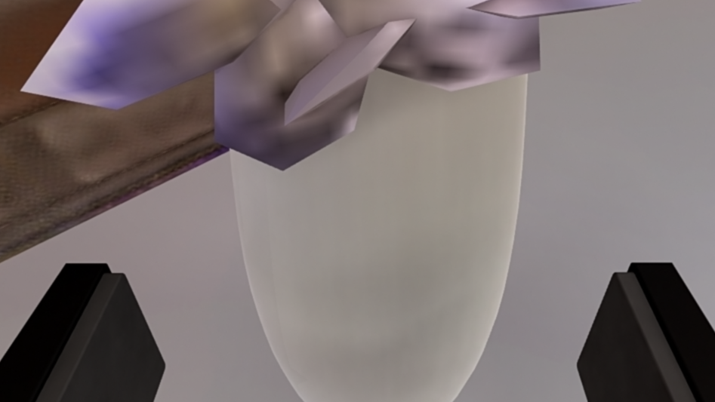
Input: the depth at the tall white vase at pixel (375, 260)?
Output: 3.8 inches
Input: the depth at the point at (232, 66)?
Output: 1.3 inches
Input: the depth at the point at (226, 24)?
Output: 1.1 inches
